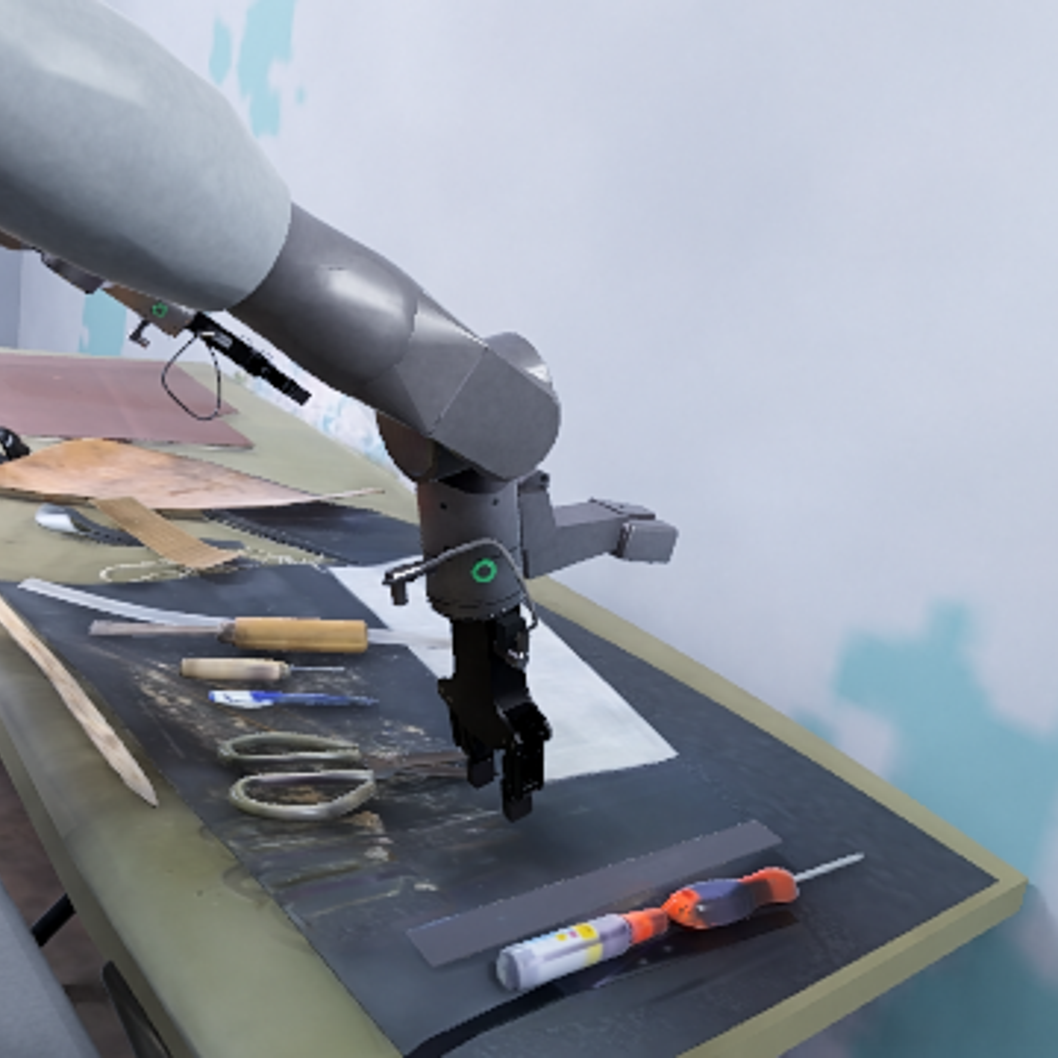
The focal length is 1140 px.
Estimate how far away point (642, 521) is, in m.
0.72
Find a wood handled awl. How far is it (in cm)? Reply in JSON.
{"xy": [271, 671], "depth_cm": 101.4}
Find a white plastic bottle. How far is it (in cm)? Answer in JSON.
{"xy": [536, 971], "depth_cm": 67.2}
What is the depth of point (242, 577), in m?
1.25
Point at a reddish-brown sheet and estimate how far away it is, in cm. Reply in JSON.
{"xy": [139, 407], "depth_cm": 187.5}
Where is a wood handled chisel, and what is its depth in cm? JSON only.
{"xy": [336, 630], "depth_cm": 108.9}
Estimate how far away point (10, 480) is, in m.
1.34
